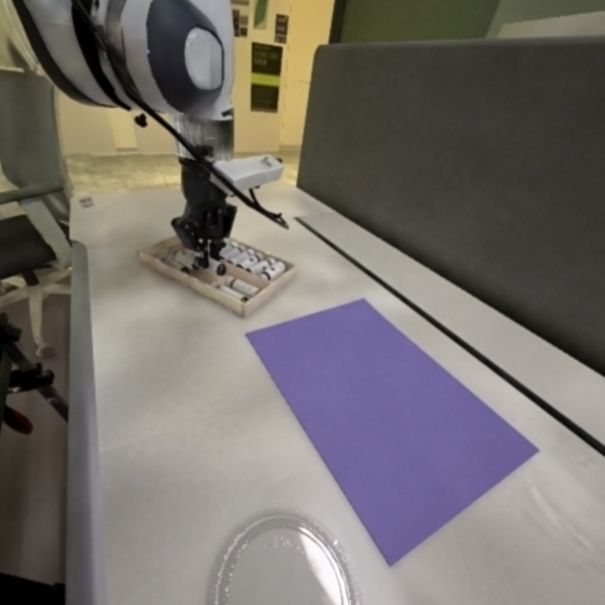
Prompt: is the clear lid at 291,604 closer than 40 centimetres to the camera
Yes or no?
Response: yes

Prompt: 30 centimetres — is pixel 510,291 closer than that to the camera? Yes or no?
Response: no

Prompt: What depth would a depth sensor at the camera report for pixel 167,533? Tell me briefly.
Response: That's 22.4 centimetres.

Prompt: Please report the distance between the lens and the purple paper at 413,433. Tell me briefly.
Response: Looks like 35.9 centimetres.

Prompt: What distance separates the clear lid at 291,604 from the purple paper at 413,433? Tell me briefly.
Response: Just about 22.5 centimetres.

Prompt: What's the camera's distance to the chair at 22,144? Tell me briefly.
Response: The depth is 110.9 centimetres.

